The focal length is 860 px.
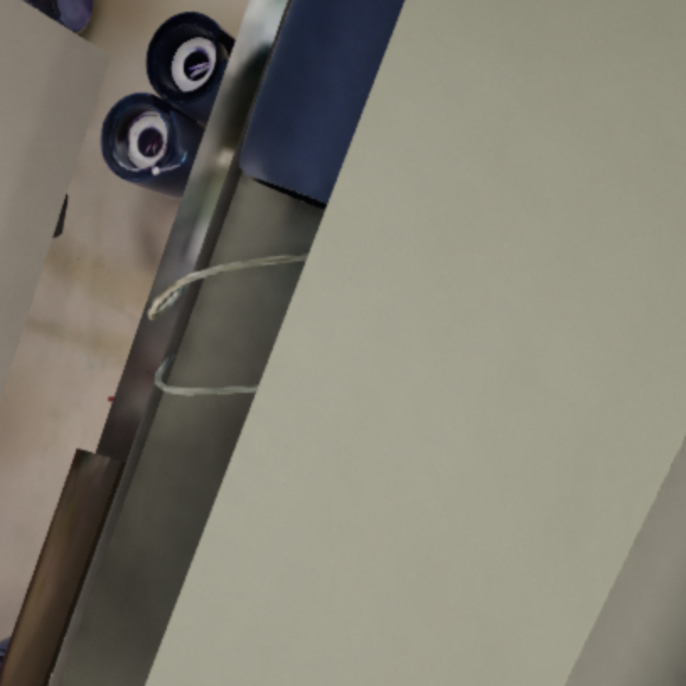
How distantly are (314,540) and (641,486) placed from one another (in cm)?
12.5

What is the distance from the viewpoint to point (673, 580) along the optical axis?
46.0cm

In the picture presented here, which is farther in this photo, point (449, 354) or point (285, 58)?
point (285, 58)

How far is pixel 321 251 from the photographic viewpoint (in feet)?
1.135

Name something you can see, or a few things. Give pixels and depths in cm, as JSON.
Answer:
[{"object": "long rectangular box", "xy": [422, 432], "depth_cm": 33.3}, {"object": "cord", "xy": [155, 305], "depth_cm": 46.4}]

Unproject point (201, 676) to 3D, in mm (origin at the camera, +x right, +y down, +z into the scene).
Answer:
(-60, 143, 357)

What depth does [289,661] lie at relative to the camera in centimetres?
34.6

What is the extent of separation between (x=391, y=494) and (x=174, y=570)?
0.257 m

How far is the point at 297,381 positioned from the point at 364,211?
0.235 feet

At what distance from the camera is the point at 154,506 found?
21.51 inches

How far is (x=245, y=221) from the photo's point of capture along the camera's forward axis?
533mm

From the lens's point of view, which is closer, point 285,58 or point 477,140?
point 477,140

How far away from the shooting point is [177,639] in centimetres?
36.0

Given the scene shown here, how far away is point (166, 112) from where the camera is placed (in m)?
0.906

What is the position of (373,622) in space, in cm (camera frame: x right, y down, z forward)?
(1.2, 11.1, 33.6)

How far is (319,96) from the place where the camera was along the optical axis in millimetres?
426

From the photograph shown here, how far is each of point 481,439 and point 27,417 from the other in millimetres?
837

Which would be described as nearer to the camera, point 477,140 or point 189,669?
point 477,140
